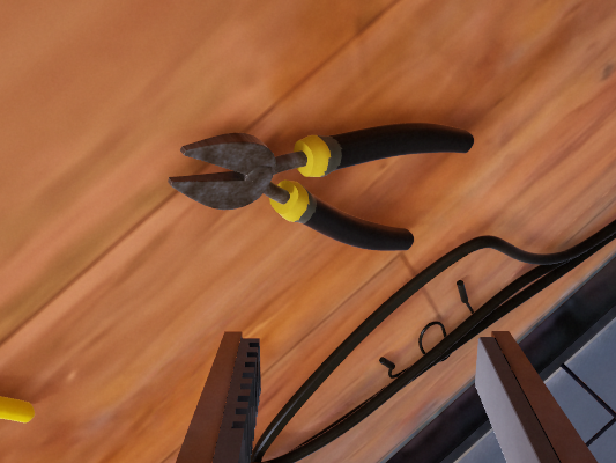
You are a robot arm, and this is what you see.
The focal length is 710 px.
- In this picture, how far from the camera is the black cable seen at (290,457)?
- The depth is 619 mm.
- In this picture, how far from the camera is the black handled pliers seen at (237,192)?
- The depth is 378 mm.
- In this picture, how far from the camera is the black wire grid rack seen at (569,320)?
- The depth is 585 mm.
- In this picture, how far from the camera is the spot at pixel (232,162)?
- The depth is 364 mm.
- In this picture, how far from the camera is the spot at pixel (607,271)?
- The depth is 590 mm.
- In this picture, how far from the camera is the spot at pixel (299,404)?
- The depth is 577 mm.
